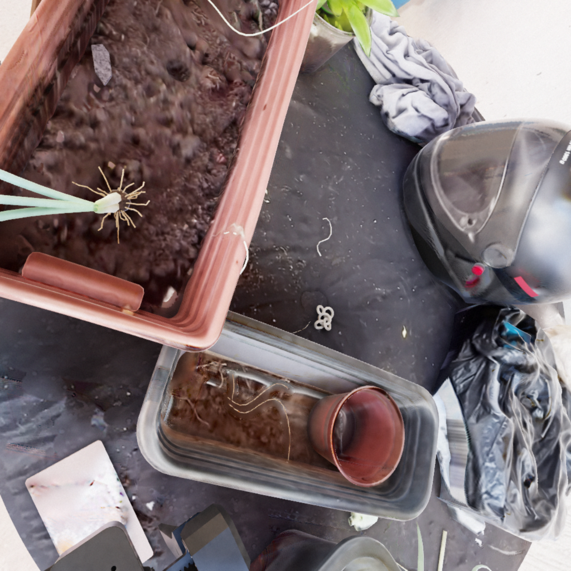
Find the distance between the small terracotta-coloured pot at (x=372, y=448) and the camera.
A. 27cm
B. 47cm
B. 47cm
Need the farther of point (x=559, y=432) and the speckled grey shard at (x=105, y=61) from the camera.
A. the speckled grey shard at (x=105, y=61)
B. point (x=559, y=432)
B. point (x=559, y=432)
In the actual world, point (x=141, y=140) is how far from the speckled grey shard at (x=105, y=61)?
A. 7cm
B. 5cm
A. 7cm
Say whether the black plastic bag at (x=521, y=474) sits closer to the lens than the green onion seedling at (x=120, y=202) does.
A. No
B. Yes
A. No
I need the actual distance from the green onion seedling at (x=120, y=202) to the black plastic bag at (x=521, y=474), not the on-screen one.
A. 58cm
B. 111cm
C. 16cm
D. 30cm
A. 58cm
